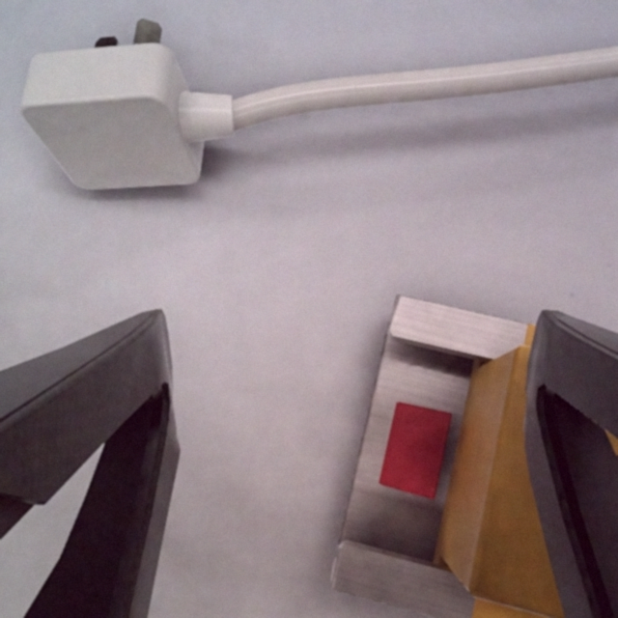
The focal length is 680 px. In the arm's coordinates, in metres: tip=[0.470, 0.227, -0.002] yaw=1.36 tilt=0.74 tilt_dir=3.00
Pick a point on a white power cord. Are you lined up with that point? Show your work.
White power cord: pixel (525, 72)
Going straight down, the gripper lands at: (346, 384)
Offset right in the image: about 0.043 m
Offset up in the image: about 0.073 m
Image right, in the arm's axes = (cos(yaw), sin(yaw)) = (cos(1.36), sin(1.36)) = (0.209, 0.978)
Image up, in the arm's axes = (-sin(yaw), cos(yaw)) = (-0.978, 0.209)
Move = offset right * image right + offset up * image up = 0.043 * (0.209, 0.978) + 0.073 * (-0.978, 0.209) = (-0.062, 0.057) m
New position = tip + move = (0.470, 0.227) + (-0.062, 0.057) = (0.408, 0.284) m
Distance to move = sqrt((-0.062)^2 + 0.057^2) = 0.084 m
Lined up (within 0.02 m)? 0.084 >= 0.02, so no
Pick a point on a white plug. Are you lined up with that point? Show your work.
White plug: pixel (108, 103)
Going straight down, the gripper lands at: (346, 384)
Offset right in the image: about -0.053 m
Offset up in the image: about 0.059 m
Image right, in the arm's axes = (cos(yaw), sin(yaw)) = (cos(1.36), sin(1.36)) = (0.209, 0.978)
Image up, in the arm's axes = (-sin(yaw), cos(yaw)) = (-0.978, 0.209)
Move = offset right * image right + offset up * image up = -0.053 * (0.209, 0.978) + 0.059 * (-0.978, 0.209) = (-0.069, -0.040) m
New position = tip + move = (0.470, 0.227) + (-0.069, -0.040) = (0.401, 0.187) m
Distance to move = sqrt((-0.069)^2 + (-0.040)^2) = 0.080 m
Lined up (within 0.02 m)? 0.080 >= 0.02, so no
